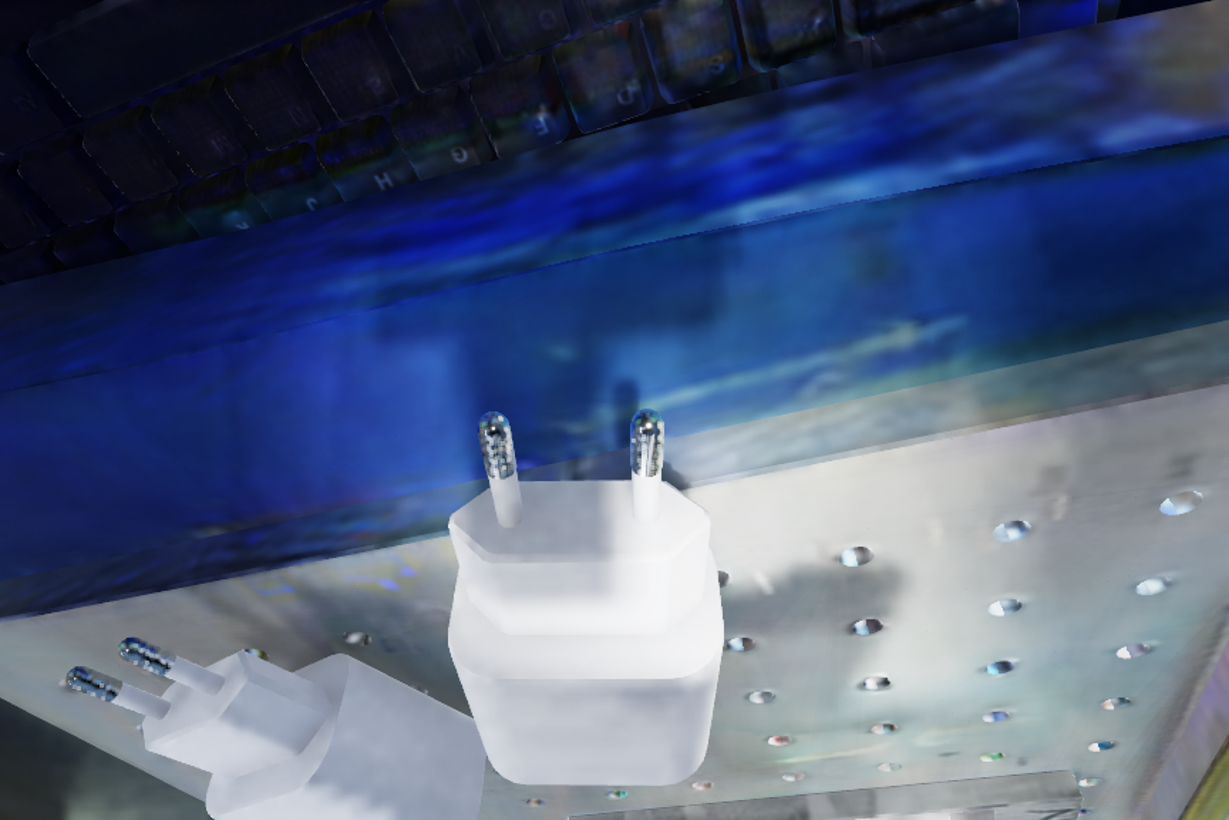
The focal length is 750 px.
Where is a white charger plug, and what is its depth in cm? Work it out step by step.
Pixel: (632, 654)
Edges: (454, 597), (719, 597)
Span in pixels = 719 − 454 = 265 px
Actual span ≈ 4.0 cm
Depth = focal length × actual span / span in pixels = 750 × 4.0 / 265 = 11.3 cm
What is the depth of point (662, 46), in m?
0.148
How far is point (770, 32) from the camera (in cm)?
14.6
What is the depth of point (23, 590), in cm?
15.8
